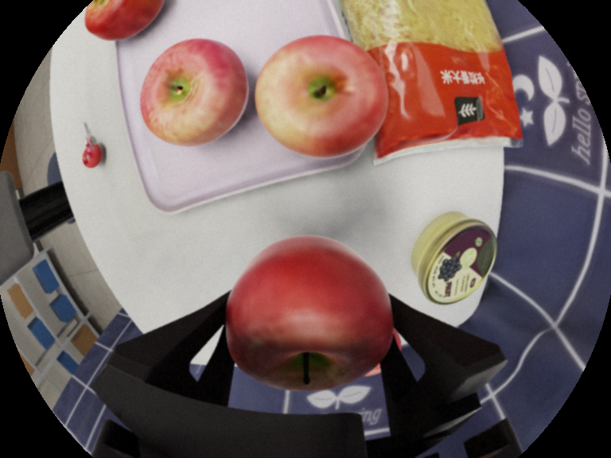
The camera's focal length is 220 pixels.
Out of the red apple near 296,285 and the spot at 220,194, which is closer in?
[a] the spot at 220,194
[b] the red apple near 296,285
[b] the red apple near 296,285
How far is the round candy tin near 415,260 from me, looking through this camera?
[a] 0.393 metres
[b] 0.201 metres
[b] 0.201 metres
Between the spot at 220,194 and the round candy tin near 415,260, how far is it?
[a] 0.061 metres
[b] 0.358 metres
[c] 0.199 metres
[d] 0.110 metres
[c] 0.199 metres
What is the true 3D distance from the red lollipop near 91,160 to the red apple near 296,285?
[a] 0.266 metres
[b] 0.186 metres
[a] 0.266 metres
